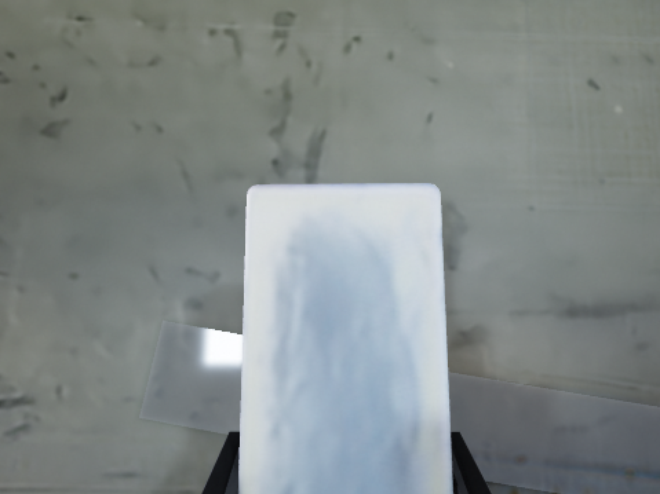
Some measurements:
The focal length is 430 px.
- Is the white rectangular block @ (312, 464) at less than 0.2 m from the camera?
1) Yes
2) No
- 1
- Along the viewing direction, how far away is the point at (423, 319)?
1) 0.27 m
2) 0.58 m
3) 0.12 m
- 3
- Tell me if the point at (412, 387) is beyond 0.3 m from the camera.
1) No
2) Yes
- 1
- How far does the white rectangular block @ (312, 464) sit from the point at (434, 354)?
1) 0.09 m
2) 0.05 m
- 2
